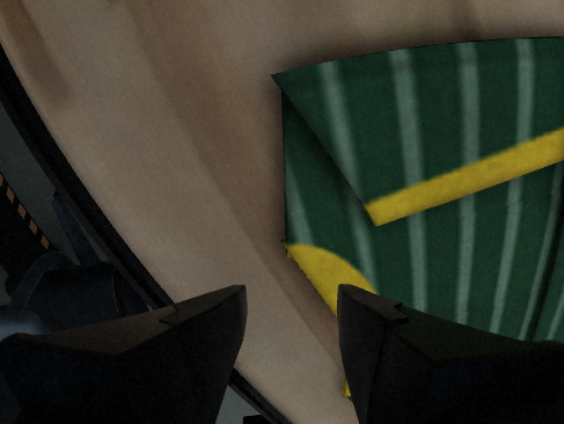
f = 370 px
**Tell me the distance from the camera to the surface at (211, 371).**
8 cm

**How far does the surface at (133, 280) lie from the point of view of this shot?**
20 cm

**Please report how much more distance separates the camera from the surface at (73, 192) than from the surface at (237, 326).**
7 cm

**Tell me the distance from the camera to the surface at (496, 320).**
20 cm

